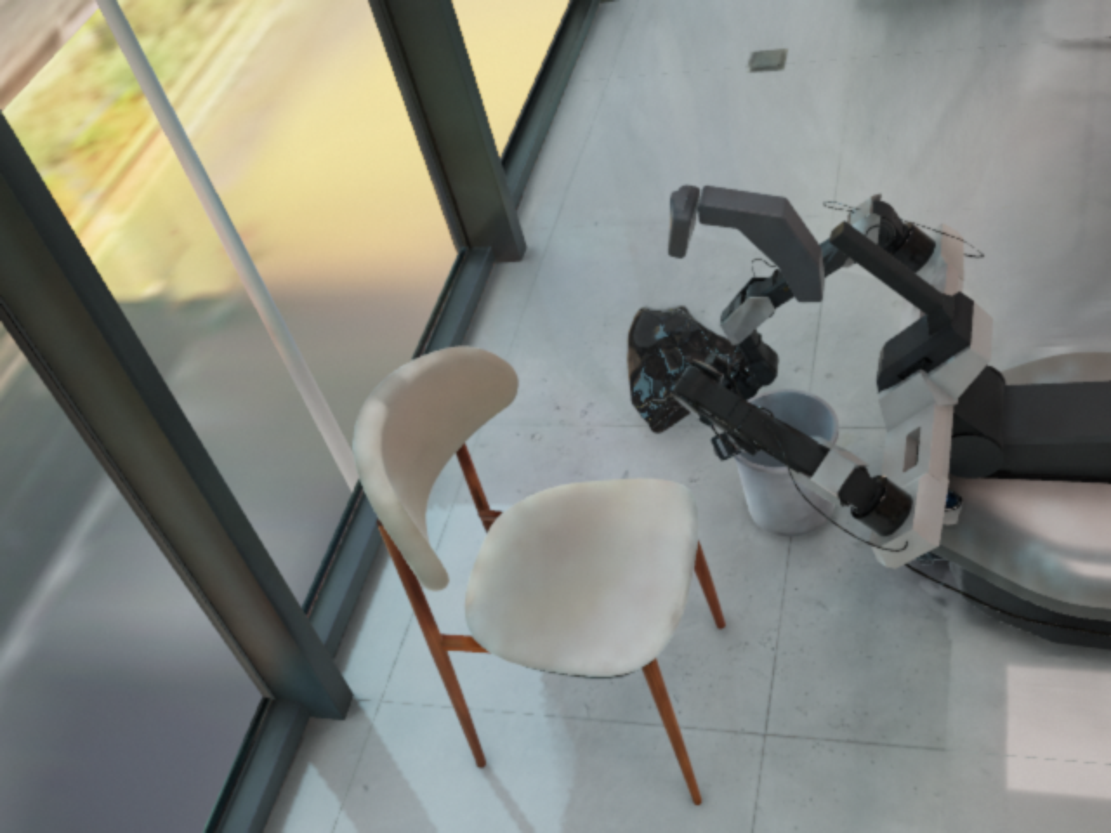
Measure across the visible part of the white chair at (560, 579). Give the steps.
Physical size ≈ 51.3 cm
Edge pixels: (423, 636), (699, 522)
Apparent size = √((699 - 423)² + (636 - 522)²) = 299 px
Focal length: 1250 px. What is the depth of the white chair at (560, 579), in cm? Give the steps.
Depth = focal length · physical size / apparent size = 1250 · 51.3 / 299 = 214.5 cm
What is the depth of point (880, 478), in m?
2.029
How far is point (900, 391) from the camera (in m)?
2.196
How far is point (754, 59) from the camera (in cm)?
404.5
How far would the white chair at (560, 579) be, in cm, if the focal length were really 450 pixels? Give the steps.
Depth = focal length · physical size / apparent size = 450 · 51.3 / 299 = 77.2 cm
